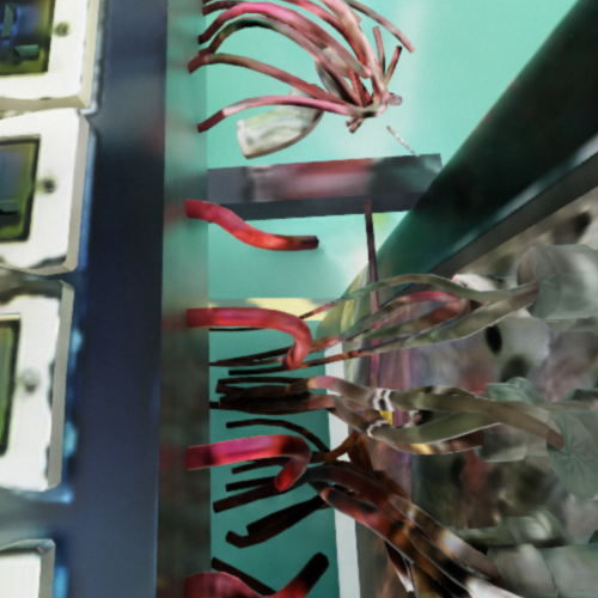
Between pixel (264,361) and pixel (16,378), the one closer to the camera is pixel (16,378).
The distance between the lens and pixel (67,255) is 6in.
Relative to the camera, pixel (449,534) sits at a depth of 5in.
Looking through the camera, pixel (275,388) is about 12in away.
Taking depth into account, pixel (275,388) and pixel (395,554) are 6in apart.
